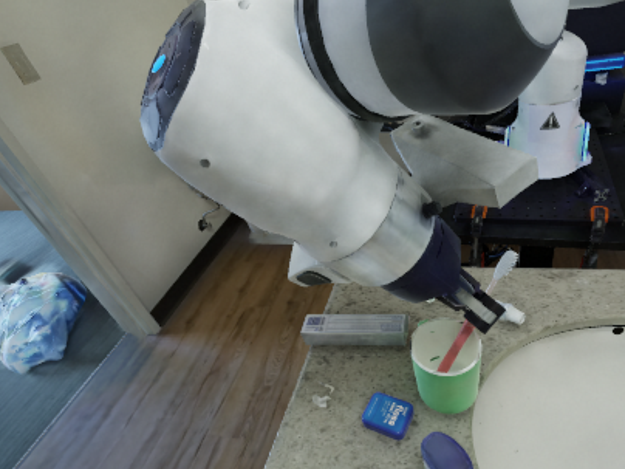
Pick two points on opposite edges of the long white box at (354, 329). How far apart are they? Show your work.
True size ~ 14.8 cm
Edge pixels: (301, 329), (408, 329)
Size in pixels = 408 - 301 = 107 px
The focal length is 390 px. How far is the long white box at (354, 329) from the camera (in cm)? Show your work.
Distance from the camera = focal length * true size / size in pixels = 390 * 14.8 / 107 = 53.9 cm
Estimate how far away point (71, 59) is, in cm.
147.6
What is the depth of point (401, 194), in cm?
24.6
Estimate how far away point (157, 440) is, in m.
1.44
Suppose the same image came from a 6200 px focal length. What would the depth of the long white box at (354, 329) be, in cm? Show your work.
Distance from the camera = focal length * true size / size in pixels = 6200 * 14.8 / 107 = 857.6 cm
